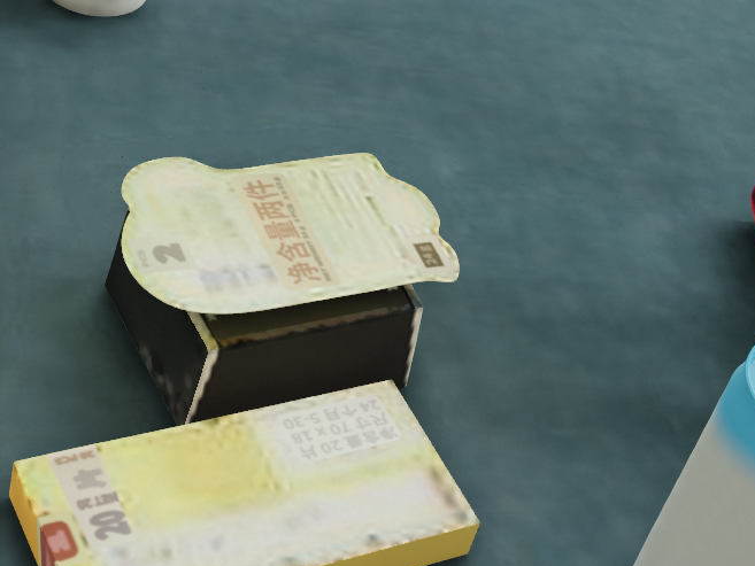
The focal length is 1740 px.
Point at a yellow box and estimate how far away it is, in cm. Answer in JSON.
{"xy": [366, 508], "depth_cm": 62.2}
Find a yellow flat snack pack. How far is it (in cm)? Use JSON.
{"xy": [191, 265], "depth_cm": 62.8}
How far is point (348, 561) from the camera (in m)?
0.61
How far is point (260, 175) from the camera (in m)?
0.67
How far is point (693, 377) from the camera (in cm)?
74.4
